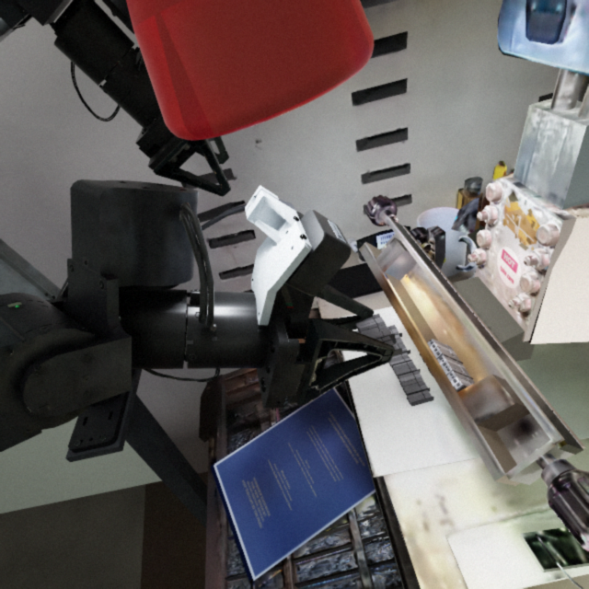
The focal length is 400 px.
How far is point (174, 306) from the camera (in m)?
0.268
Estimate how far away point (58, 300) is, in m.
0.266
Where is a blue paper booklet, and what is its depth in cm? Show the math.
Location: (314, 483)
Edge pixels: (261, 433), (324, 529)
Size in pixels = √((324 - 261)² + (529 - 433)²) = 115 px
True size ≈ 21.1 cm
Depth = focal length × true size / size in pixels = 400 × 21.1 / 115 = 73.4 cm
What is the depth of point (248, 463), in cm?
75.2
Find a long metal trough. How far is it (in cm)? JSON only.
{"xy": [510, 398], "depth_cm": 23.7}
